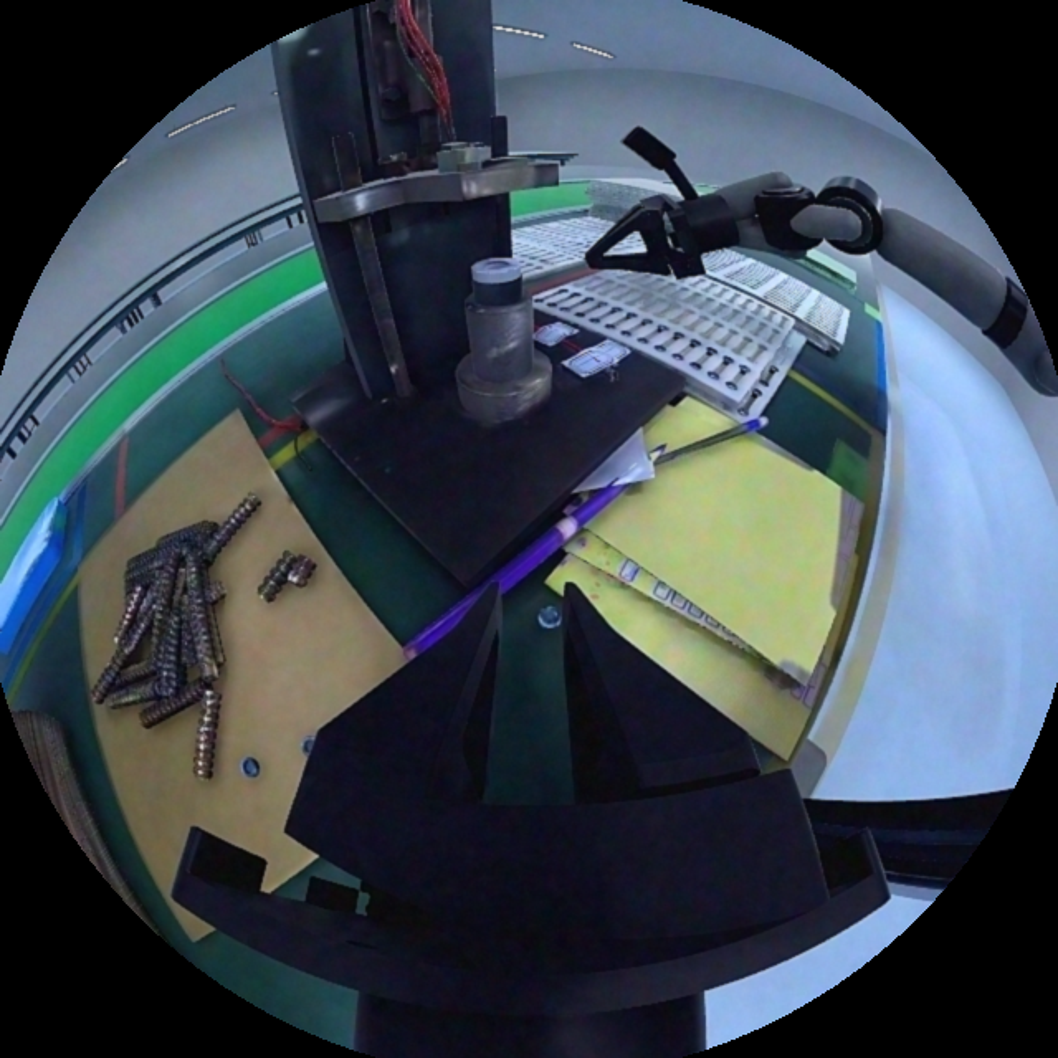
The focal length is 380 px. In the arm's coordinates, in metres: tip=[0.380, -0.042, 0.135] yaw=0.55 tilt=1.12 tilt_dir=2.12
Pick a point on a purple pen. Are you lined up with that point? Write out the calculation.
Purple pen: at (526, 564)
Where the gripper would land if lowered straight down: (533, 640)
Error right in the image ~ -0.003 m
Error up in the image ~ 0.032 m
Image right, in the arm's axes = (cos(yaw), sin(yaw)) = (cos(0.55), sin(0.55)) = (0.853, 0.523)
Image up, in the arm's axes = (-sin(yaw), cos(yaw)) = (-0.523, 0.853)
Move = error right * image right + error up * image up = -0.003 * (0.853, 0.523) + 0.032 * (-0.523, 0.853) = (-0.019, 0.026) m
Goal = tip + move = (0.380, -0.042) + (-0.019, 0.026) = (0.361, -0.016) m
Length of the move = sqrt((-0.019)**2 + 0.026**2) = 0.032 m
Lined up (within 0.02 m)? 0.032 >= 0.02, so no
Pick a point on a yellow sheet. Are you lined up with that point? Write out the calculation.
Yellow sheet: at (723, 551)
Where the gripper would land if lowered straight down: (533, 640)
Error right in the image ~ 0.096 m
Error up in the image ~ 0.038 m
Image right, in the arm's axes = (cos(yaw), sin(yaw)) = (cos(0.55), sin(0.55)) = (0.853, 0.523)
Image up, in the arm's axes = (-sin(yaw), cos(yaw)) = (-0.523, 0.853)
Move = error right * image right + error up * image up = 0.096 * (0.853, 0.523) + 0.038 * (-0.523, 0.853) = (0.062, 0.083) m
Goal = tip + move = (0.380, -0.042) + (0.062, 0.083) = (0.442, 0.041) m
Length of the move = sqrt(0.062**2 + 0.083**2) = 0.104 m
Lined up (within 0.02 m)? 0.104 >= 0.02, so no
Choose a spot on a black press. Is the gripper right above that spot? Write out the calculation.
Black press: at (447, 400)
Where the gripper would land if lowered straight down: (533, 640)
Error right in the image ~ -0.054 m
Error up in the image ~ 0.143 m
Image right, in the arm's axes = (cos(yaw), sin(yaw)) = (cos(0.55), sin(0.55)) = (0.853, 0.523)
Image up, in the arm's axes = (-sin(yaw), cos(yaw)) = (-0.523, 0.853)
Move = error right * image right + error up * image up = -0.054 * (0.853, 0.523) + 0.143 * (-0.523, 0.853) = (-0.121, 0.094) m
Goal = tip + move = (0.380, -0.042) + (-0.121, 0.094) = (0.259, 0.052) m
Length of the move = sqrt((-0.121)**2 + 0.094**2) = 0.153 m
Lined up (within 0.02 m)? 0.153 >= 0.02, so no
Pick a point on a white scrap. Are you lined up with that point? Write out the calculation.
White scrap: at (610, 468)
Where the gripper would land if lowered straight down: (533, 640)
Error right in the image ~ 0.043 m
Error up in the image ~ 0.089 m
Image right, in the arm's axes = (cos(yaw), sin(yaw)) = (cos(0.55), sin(0.55)) = (0.853, 0.523)
Image up, in the arm's axes = (-sin(yaw), cos(yaw)) = (-0.523, 0.853)
Move = error right * image right + error up * image up = 0.043 * (0.853, 0.523) + 0.089 * (-0.523, 0.853) = (-0.010, 0.098) m
Goal = tip + move = (0.380, -0.042) + (-0.010, 0.098) = (0.370, 0.056) m
Length of the move = sqrt((-0.010)**2 + 0.098**2) = 0.099 m
Lined up (within 0.02 m)? 0.099 >= 0.02, so no
